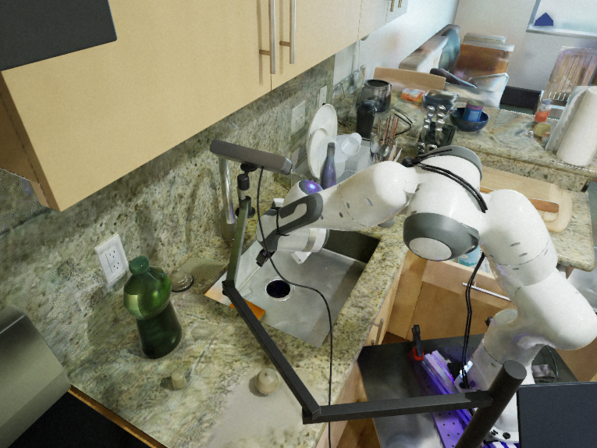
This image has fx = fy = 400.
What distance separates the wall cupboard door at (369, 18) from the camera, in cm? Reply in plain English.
Along the camera's viewing axis, the wall cupboard door at (369, 18) is 126.0 cm out.

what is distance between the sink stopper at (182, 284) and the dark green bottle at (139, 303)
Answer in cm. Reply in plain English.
A string stretched from the sink stopper at (182, 284) to the dark green bottle at (139, 303) would measure 31.4 cm.

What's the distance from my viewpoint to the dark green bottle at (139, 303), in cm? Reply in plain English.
The camera is separated from the dark green bottle at (139, 303) by 86.8 cm.

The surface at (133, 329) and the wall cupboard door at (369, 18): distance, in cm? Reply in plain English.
As the crow flies, the surface at (133, 329) to the wall cupboard door at (369, 18) is 116.6 cm.

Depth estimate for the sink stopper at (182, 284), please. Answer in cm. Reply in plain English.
The sink stopper at (182, 284) lies at roughly 118.2 cm from the camera.

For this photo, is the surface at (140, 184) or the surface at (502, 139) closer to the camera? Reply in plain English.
Of the surface at (140, 184) and the surface at (502, 139), the camera is closer to the surface at (140, 184).

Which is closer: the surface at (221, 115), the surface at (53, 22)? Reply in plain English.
When the surface at (221, 115) and the surface at (53, 22) are compared by distance to the camera, the closer is the surface at (53, 22).

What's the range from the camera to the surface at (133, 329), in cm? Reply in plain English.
Along the camera's viewing axis, the surface at (133, 329) is 106.5 cm out.

